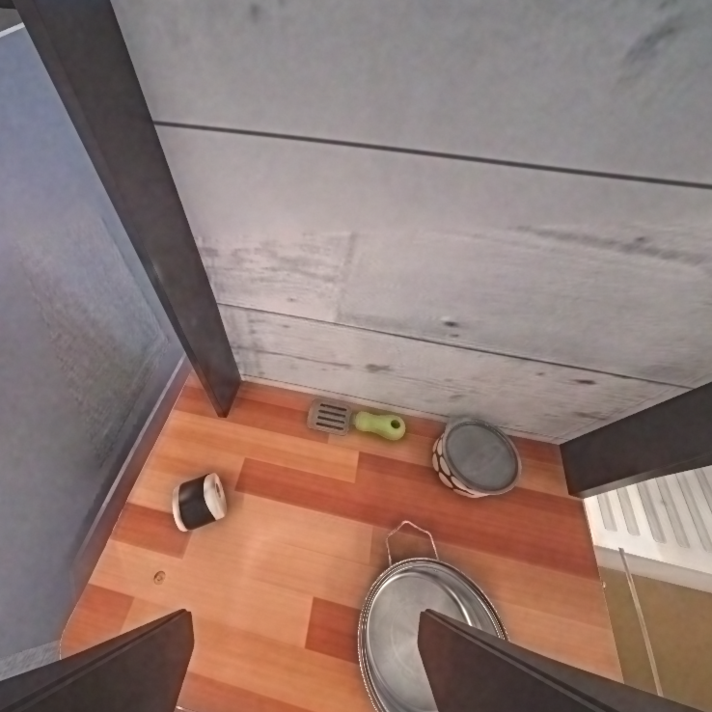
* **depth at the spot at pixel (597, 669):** 9.4 inches
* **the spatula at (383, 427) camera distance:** 11.4 inches
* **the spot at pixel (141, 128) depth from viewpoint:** 4.6 inches
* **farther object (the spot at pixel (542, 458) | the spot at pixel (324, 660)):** The spot at pixel (542, 458)
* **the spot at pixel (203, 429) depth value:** 10.7 inches
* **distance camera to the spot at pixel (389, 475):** 11.2 inches
